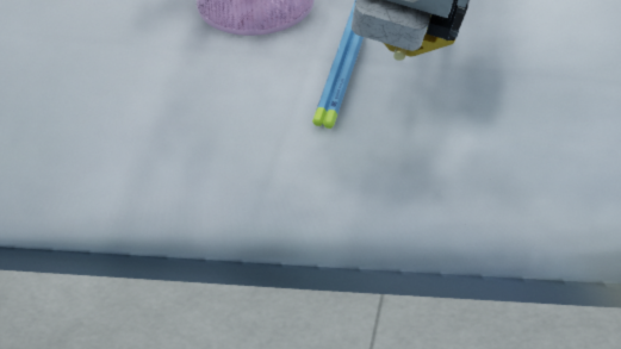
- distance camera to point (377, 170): 1145 mm
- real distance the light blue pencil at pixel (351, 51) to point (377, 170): 115 mm
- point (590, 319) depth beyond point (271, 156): 932 mm
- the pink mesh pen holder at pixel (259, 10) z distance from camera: 1245 mm
